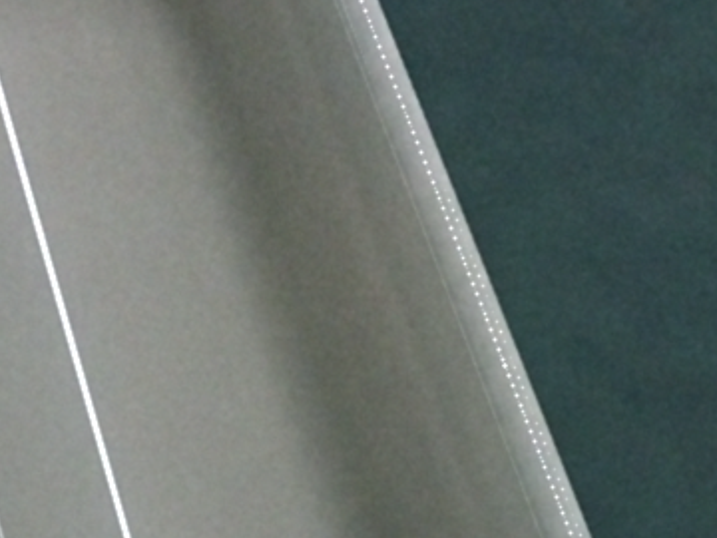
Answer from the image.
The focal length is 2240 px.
[INFO] pixel [672, 208] distance from lens (cm): 21.1
[INFO] closer: pixel [618, 281] or pixel [204, 102]: pixel [204, 102]
[INFO] point-to-point distance pixel [528, 154]–pixel [556, 497] (cm): 13.6
[INFO] closest to lens, pixel [142, 321] or pixel [528, 154]: pixel [142, 321]
[INFO] depth at pixel [349, 457] (cm): 10.3
[INFO] pixel [556, 497] z-depth (cm): 8.3
[INFO] estimated 3D distance, pixel [142, 321] to pixel [672, 208] (cm): 10.8
